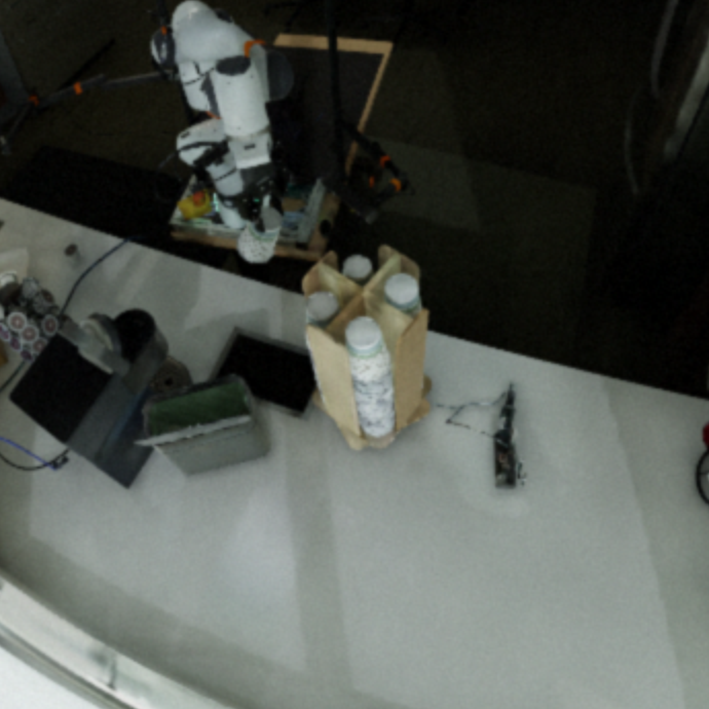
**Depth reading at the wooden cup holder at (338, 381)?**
1.18 m

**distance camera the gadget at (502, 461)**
1.32 m

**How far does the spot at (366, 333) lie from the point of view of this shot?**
1.04 m

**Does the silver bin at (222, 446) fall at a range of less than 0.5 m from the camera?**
no

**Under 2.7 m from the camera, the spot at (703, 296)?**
yes

